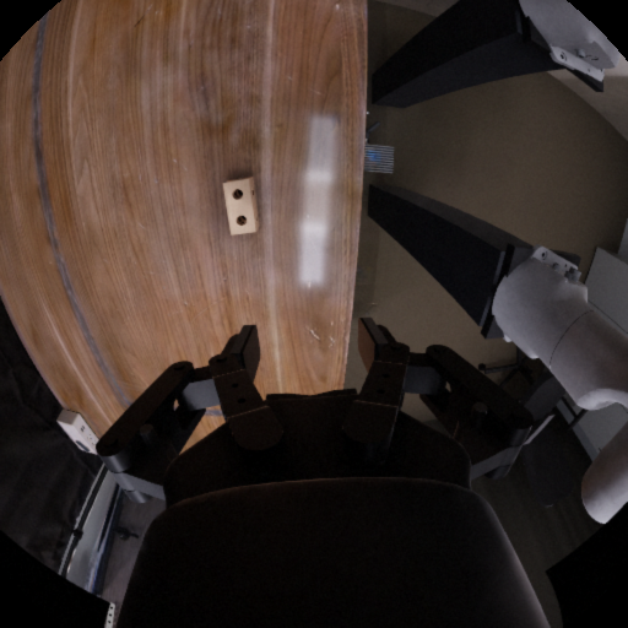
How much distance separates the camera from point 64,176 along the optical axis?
9.61 inches

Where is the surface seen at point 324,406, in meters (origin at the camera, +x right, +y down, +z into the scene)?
(0.003, 0.029, 0.083)

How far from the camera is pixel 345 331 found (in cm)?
41.2

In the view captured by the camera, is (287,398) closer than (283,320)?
Yes

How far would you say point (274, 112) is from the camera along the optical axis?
24.9 centimetres

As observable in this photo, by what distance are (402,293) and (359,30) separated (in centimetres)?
128.4

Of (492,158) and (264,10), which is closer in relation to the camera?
(264,10)

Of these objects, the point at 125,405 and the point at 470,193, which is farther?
the point at 470,193

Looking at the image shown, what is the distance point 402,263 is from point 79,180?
4.243 feet

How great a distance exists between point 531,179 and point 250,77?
1.572m

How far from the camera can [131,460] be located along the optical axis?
0.063 m

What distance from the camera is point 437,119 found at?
0.927m

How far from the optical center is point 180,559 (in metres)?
0.021

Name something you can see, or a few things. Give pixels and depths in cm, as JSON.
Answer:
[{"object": "white power strip box", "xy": [76, 422], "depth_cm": 48.6}, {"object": "wooden block", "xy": [237, 205], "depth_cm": 27.6}]

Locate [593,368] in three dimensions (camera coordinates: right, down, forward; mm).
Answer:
(321, 63, 199)

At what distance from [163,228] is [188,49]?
0.233m

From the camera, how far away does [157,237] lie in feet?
1.031

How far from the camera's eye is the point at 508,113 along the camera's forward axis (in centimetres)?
87.3
